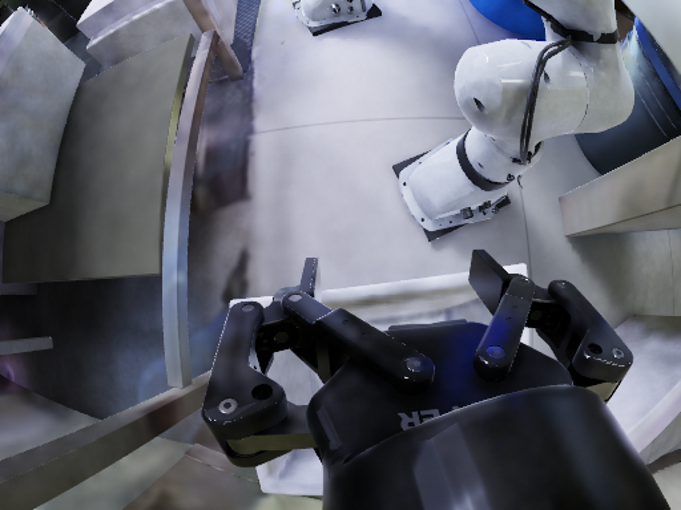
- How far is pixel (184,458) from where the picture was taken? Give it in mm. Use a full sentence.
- The depth of pixel (184,458) is 510 mm.
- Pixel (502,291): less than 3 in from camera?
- no
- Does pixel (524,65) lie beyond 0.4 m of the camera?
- no
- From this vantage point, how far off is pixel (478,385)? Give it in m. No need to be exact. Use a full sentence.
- Pixel (478,385) sits 0.07 m from the camera.
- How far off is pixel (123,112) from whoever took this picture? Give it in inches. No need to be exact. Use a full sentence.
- The range from the camera to pixel (123,112) is 18 in.
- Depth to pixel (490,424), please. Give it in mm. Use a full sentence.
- Pixel (490,424) appears at a camera distance of 37 mm.
